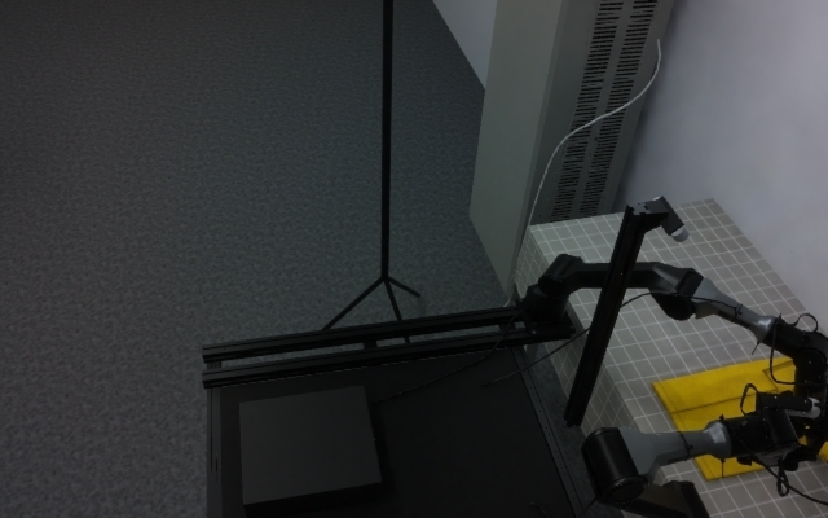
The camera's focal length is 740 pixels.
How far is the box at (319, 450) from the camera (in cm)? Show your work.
True size: about 25.9 cm
Endpoints: (240, 462), (375, 443)
Size in pixels = sqrt((375 - 240)^2 + (462 - 443)^2) = 136 px
Distance = focal length * true size / size in pixels = 740 * 25.9 / 136 = 140.9 cm
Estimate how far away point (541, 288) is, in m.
1.667
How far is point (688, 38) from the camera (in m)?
2.146
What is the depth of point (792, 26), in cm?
174.4
